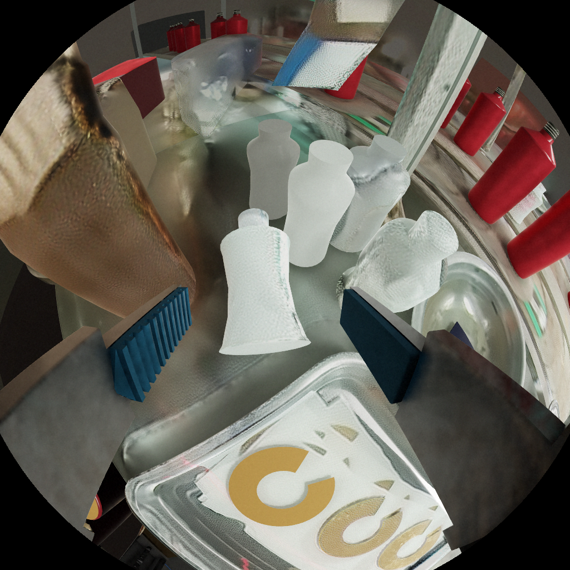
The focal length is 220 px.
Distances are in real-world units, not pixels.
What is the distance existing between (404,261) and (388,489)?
203 millimetres

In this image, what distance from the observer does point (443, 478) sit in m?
0.023

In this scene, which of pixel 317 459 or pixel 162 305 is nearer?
pixel 162 305

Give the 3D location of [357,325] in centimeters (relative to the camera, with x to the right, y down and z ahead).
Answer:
(2.5, 1.4, 7.2)

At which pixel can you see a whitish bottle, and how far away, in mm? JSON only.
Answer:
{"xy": [399, 275], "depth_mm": 113}

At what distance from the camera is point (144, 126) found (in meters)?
0.192

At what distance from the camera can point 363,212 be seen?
0.160 metres

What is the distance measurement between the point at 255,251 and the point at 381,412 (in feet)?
0.532

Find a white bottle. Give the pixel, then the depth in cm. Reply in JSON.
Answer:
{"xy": [255, 329], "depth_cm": 12.1}

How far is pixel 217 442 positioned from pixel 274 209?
0.201 m

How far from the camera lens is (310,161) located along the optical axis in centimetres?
11.1

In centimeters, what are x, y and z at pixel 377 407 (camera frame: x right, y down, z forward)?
(7.7, 10.2, 15.3)

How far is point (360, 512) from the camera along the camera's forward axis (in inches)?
4.47

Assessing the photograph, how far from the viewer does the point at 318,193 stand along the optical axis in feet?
0.394

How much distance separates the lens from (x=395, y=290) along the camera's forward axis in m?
0.121

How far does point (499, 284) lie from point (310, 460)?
0.275 meters

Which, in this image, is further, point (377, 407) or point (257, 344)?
point (377, 407)

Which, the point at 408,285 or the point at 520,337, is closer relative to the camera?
the point at 408,285

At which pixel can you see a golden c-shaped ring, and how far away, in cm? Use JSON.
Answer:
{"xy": [240, 479], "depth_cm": 12.3}

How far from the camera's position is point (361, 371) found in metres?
0.151
